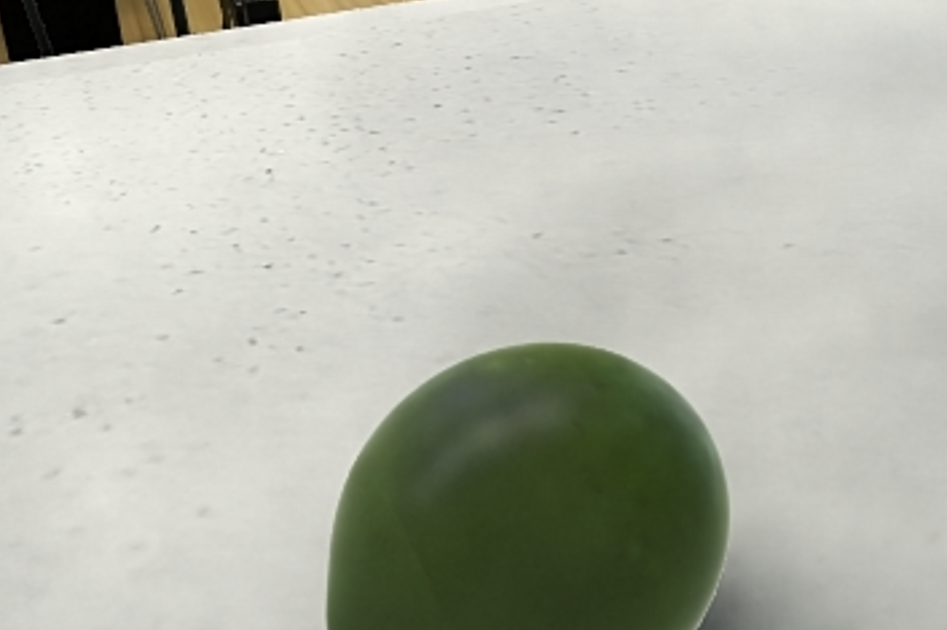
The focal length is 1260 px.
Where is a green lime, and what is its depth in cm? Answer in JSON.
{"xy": [543, 526], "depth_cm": 17.9}
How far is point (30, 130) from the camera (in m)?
0.40
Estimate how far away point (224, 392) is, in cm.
28.2
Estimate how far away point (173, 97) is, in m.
0.42
